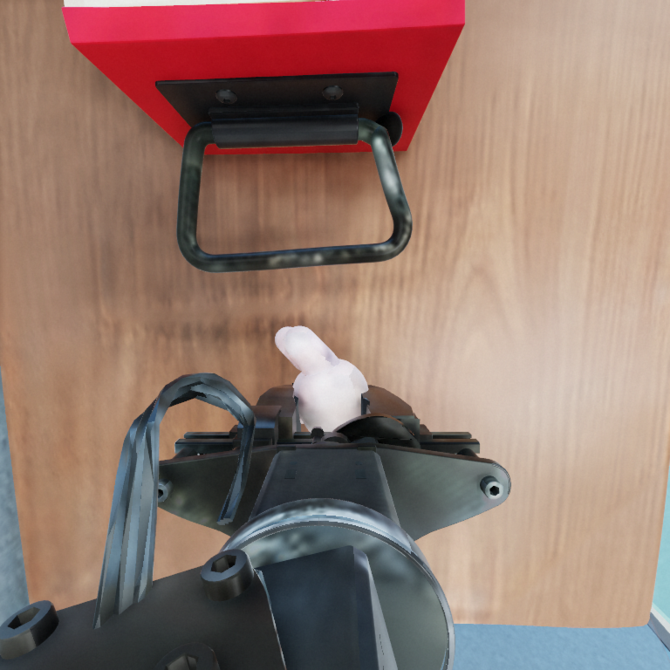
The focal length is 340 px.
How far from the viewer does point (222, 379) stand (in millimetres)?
66

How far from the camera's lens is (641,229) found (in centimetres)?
18.7

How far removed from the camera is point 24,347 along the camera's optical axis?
0.20 m

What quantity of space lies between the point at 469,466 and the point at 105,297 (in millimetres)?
203

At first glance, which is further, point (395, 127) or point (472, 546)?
point (472, 546)

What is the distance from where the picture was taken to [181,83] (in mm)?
117

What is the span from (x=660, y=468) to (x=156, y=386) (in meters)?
0.30

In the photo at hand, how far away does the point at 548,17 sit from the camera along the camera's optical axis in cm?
17.4

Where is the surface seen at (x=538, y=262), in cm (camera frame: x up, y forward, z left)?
(4.1, 18.9, -11.3)

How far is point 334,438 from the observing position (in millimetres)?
100

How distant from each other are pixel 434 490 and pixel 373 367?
0.10 m

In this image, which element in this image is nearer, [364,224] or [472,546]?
[364,224]

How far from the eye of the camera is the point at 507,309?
0.631ft

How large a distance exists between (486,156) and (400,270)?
75mm

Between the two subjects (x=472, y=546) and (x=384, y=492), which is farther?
(x=472, y=546)

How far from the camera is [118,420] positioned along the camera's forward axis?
202 millimetres

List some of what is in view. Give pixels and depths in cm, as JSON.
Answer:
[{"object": "drawer", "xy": [382, 61], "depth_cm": 11.1}]

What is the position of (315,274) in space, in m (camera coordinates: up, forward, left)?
(0.034, 0.190, 0.011)
